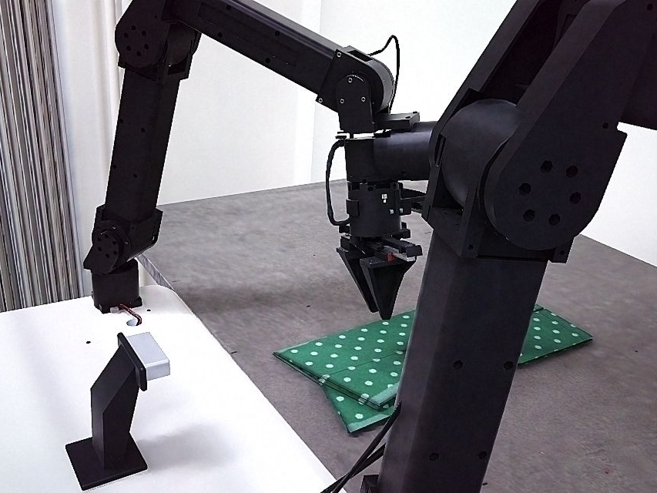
[request] Give me the range from the camera to the spot at pixel <175, 388>. Answer in a sentence.
[reply] Seen from the camera, the spot at pixel <175, 388> lies at a depth of 75.3 cm.
[request] does the spot at pixel <214, 36> sit closer to the lens than the spot at pixel <303, 142> does
Write 1 for yes and 0 for no.
[reply] 1
[request] Give the depth of the spot at pixel <299, 434> relative to the camera. Answer in a sentence.
[reply] Relative to the camera, the spot at pixel <299, 434> sits at a depth of 69.9 cm.
[request] is the spot at pixel <279, 196> behind the spot at pixel <279, 260> depth-wise
Write 1 for yes and 0 for no.
[reply] 1
[request] Tell me the distance from the viewpoint to the spot at pixel <446, 403>. Answer in a sentence.
[reply] In this image, the depth of the spot at pixel <446, 403> is roughly 35.4 cm.
[request] How long would a straight line from the spot at pixel <299, 434> to the spot at pixel <175, 388> be? Reply in plain English.
[reply] Straight-line distance, the spot at pixel <299, 434> to the spot at pixel <175, 388>: 15.6 cm.
